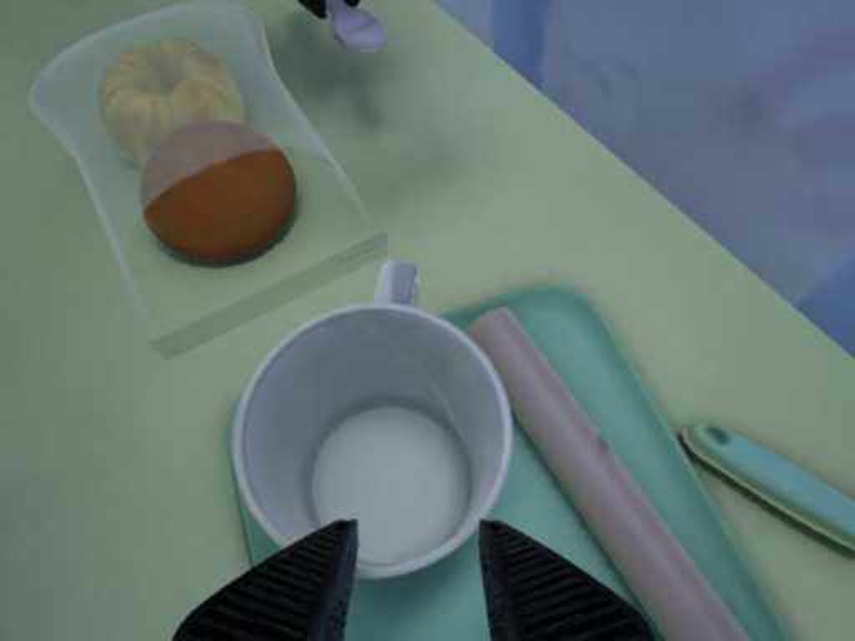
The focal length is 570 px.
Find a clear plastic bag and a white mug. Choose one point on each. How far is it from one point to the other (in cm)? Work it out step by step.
Clear plastic bag: at (121, 127), depth ≈ 32.0 cm
White mug: at (368, 418), depth ≈ 30.6 cm
Gap across the image ≈ 21.5 cm
Depth gap = 32.0 - 30.6 = 1.4 cm
Total distance = sqrt(gap across the image^2 + depth gap^2) = sqrt(21.5^2 + 1.4^2) = 21.5 cm
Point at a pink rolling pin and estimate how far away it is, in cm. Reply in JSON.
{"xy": [707, 620], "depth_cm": 23.7}
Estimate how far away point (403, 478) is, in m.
0.29
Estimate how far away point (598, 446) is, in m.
0.27
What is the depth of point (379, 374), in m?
0.28
